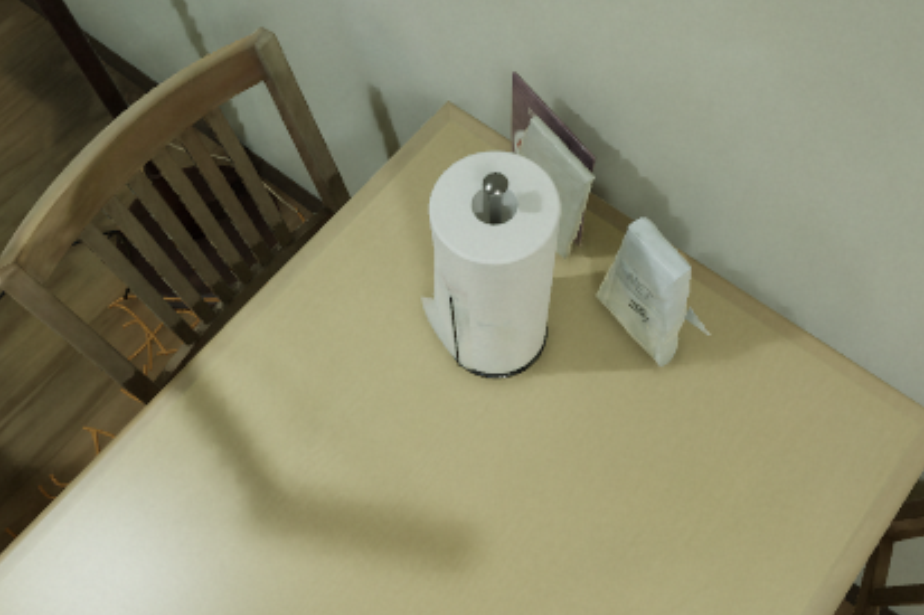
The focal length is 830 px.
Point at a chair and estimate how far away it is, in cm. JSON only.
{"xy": [101, 177], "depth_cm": 102.6}
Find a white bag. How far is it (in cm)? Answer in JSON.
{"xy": [661, 276], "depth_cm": 84.0}
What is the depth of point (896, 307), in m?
0.869
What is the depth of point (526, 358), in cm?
96.9
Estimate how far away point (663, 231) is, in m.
1.050
